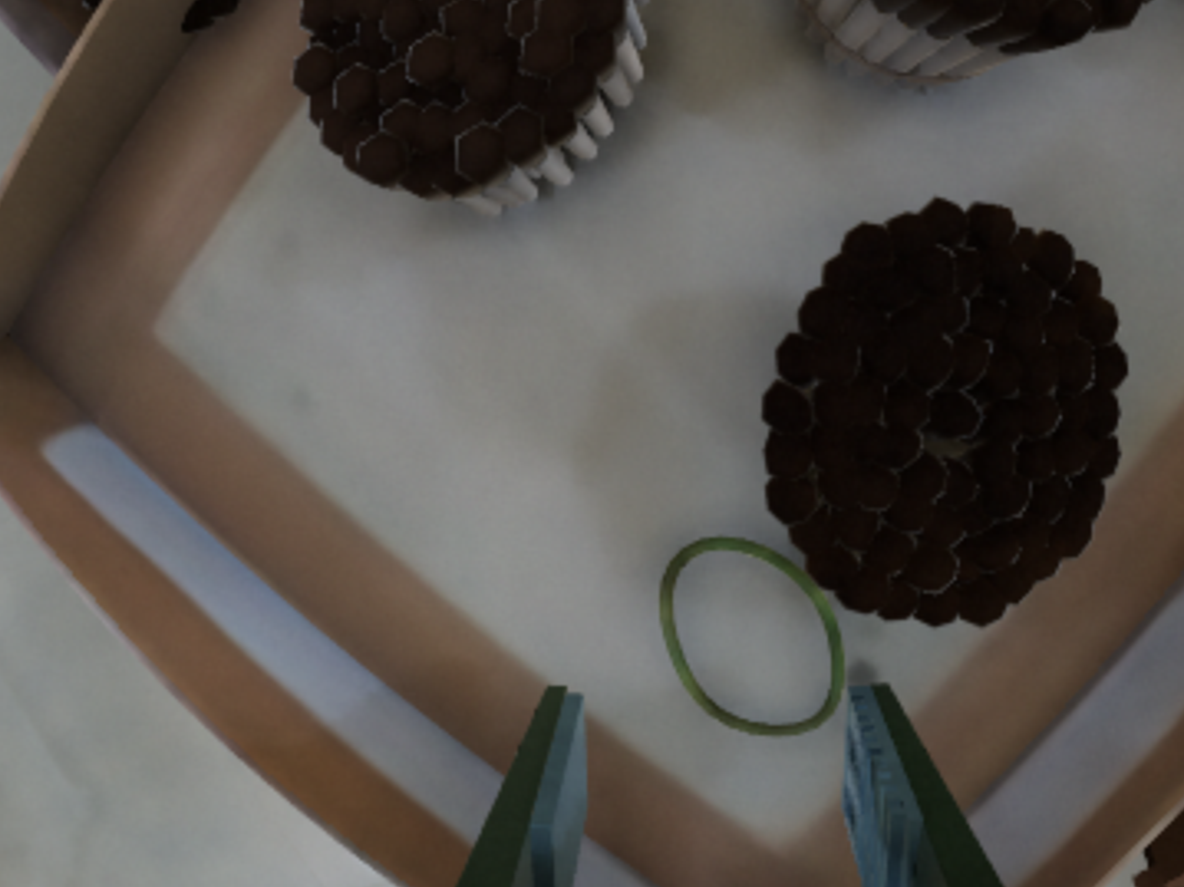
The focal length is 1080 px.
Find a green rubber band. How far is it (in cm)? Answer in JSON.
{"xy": [839, 667], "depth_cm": 21.4}
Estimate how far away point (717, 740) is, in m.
0.218
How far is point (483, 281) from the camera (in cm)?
21.2
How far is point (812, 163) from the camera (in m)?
0.209
